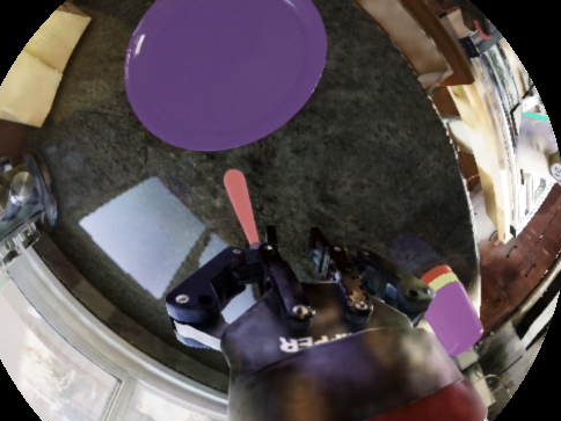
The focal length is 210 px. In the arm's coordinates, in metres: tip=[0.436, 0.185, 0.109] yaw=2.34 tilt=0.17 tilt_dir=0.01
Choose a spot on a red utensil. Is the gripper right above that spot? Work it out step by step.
Red utensil: pixel (231, 181)
Spot straight below the gripper: (290, 215)
Error right in the image ≈ -0.061 m
Error up in the image ≈ 0.032 m
Image right, in the arm's axes = (cos(yaw), sin(yaw)) = (cos(2.34), sin(2.34)) = (-0.696, 0.718)
Image up, in the arm's axes = (-sin(yaw), cos(yaw)) = (-0.718, -0.696)
Move = error right × image right + error up × image up = -0.061 × (-0.696, 0.718) + 0.032 × (-0.718, -0.696) = (0.019, -0.066) m
New position = tip + move = (0.436, 0.185) + (0.019, -0.066) = (0.455, 0.119) m
Distance to move = √(0.019² + (-0.066)²) = 0.069 m
Lined up (within 0.02 m)? 0.069 ≥ 0.02, so no
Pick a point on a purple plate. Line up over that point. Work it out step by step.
Purple plate: pixel (215, 78)
Spot straight below the gripper: (290, 215)
Error right in the image ≈ -0.080 m
Error up in the image ≈ 0.130 m
Image right, in the arm's axes = (cos(yaw), sin(yaw)) = (cos(2.34), sin(2.34)) = (-0.696, 0.718)
Image up, in the arm's axes = (-sin(yaw), cos(yaw)) = (-0.718, -0.696)
Move = error right × image right + error up × image up = -0.080 × (-0.696, 0.718) + 0.130 × (-0.718, -0.696) = (-0.038, -0.148) m
New position = tip + move = (0.436, 0.185) + (-0.038, -0.148) = (0.398, 0.037) m
Distance to move = √((-0.038)² + (-0.148)²) = 0.153 m
Lined up already (within 0.02 m)? 0.153 ≥ 0.02, so no
